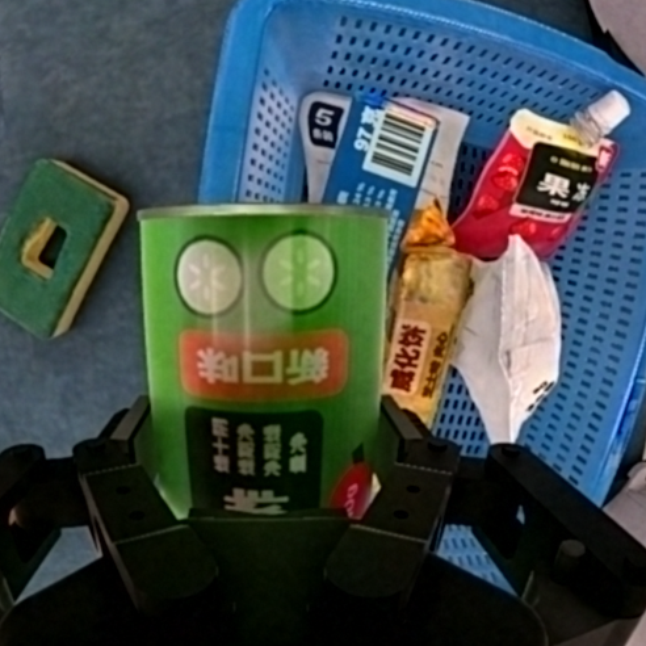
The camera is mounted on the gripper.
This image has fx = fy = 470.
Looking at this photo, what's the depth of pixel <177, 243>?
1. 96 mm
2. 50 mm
1.
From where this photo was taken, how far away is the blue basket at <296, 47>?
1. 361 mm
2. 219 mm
2.
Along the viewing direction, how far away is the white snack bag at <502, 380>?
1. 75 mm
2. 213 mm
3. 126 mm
2.
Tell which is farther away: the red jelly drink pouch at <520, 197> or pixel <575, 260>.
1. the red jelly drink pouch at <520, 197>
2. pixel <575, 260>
2.
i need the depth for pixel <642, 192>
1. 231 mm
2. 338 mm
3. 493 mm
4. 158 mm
1.
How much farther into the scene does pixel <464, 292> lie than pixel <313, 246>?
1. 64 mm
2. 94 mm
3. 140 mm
3.
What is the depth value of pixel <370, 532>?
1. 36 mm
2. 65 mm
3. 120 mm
2.
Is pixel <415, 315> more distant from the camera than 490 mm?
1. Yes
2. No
2.
